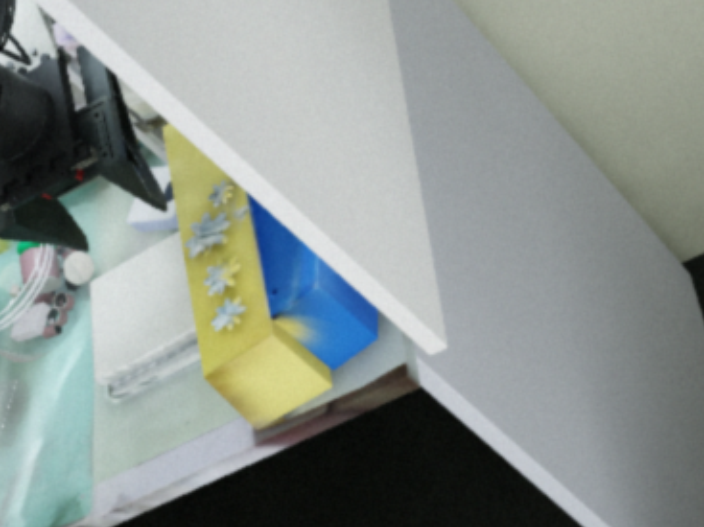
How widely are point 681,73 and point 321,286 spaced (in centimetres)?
77.7

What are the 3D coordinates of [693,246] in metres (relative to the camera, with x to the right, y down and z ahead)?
(0.386, -0.020, 2.025)

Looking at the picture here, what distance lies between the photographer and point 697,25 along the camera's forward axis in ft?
5.781

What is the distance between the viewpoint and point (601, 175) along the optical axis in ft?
6.146

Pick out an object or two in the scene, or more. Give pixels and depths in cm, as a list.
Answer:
- yellow box (263, 391): 119.0 cm

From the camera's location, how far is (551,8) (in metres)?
1.724

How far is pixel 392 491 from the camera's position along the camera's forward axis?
6.925 ft

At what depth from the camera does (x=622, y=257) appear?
179.7cm

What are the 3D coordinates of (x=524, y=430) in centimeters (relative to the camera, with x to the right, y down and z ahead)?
(12.8, 12.4, 132.1)

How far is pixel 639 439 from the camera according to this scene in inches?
61.73

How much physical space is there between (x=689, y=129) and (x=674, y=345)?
0.234 m

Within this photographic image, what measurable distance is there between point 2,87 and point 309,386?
29.3cm

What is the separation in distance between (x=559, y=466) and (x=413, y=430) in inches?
31.31

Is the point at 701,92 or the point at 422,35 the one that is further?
the point at 701,92

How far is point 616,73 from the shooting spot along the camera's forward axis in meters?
1.802

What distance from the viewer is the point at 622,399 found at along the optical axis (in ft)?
5.172
